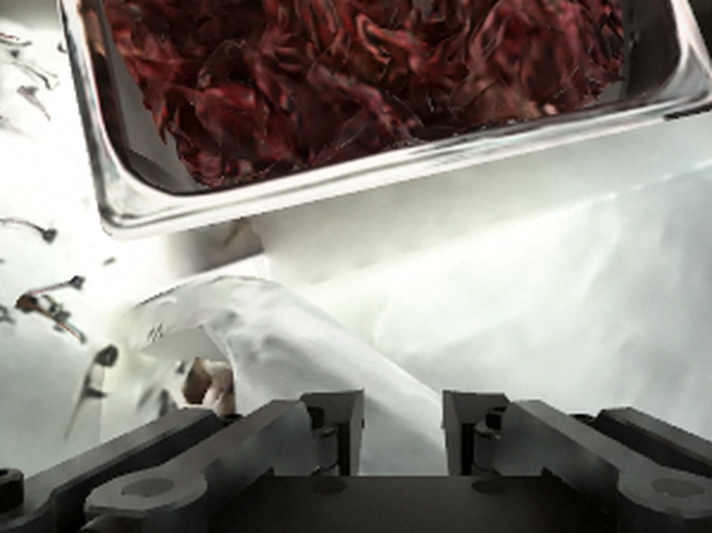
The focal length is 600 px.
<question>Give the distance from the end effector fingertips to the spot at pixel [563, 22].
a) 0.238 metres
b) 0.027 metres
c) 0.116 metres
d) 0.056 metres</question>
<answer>a</answer>
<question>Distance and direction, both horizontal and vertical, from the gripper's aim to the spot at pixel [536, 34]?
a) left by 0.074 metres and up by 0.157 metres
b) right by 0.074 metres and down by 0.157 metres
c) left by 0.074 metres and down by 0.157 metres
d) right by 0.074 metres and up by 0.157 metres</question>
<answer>d</answer>
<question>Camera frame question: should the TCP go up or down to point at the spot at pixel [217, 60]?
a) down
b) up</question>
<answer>b</answer>
